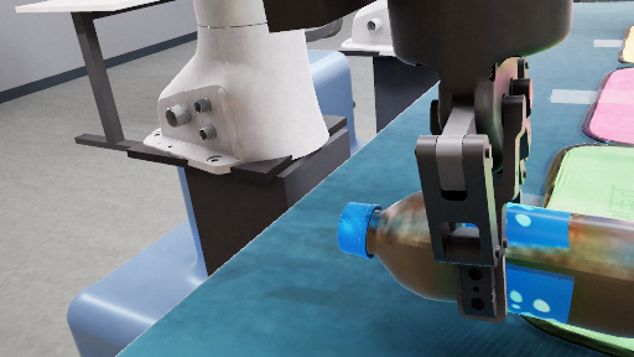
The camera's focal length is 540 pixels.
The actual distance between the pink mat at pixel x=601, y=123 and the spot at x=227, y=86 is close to forty centimetres.
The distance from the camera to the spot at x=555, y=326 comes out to thirty-one centimetres.
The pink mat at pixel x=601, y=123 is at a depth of fifty-eight centimetres.
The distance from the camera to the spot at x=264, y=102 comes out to fifty-five centimetres.
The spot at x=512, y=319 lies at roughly thirty-two centimetres from the camera.
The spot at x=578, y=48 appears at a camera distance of eighty-eight centimetres.
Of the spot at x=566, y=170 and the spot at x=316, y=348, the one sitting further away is the spot at x=566, y=170.
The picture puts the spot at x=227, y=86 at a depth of fifty-four centimetres.
